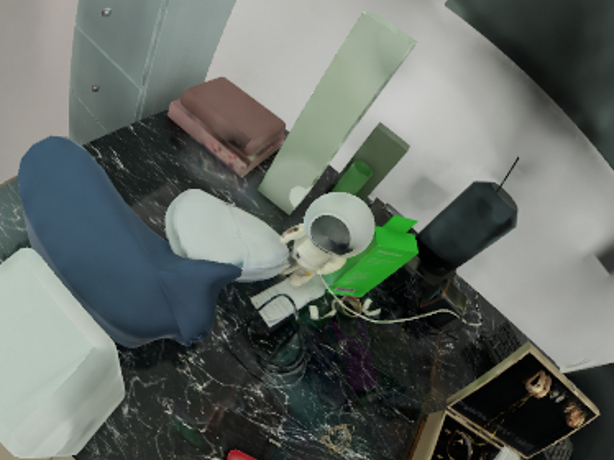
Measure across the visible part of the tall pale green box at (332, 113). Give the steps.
Physical span ≈ 8.3 cm
Edge pixels: (310, 98), (354, 128)
Span in the image = √((354 - 310)² + (128 - 98)²) = 53 px
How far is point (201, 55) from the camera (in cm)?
76.1
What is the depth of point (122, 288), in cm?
29.1
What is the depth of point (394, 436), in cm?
43.2
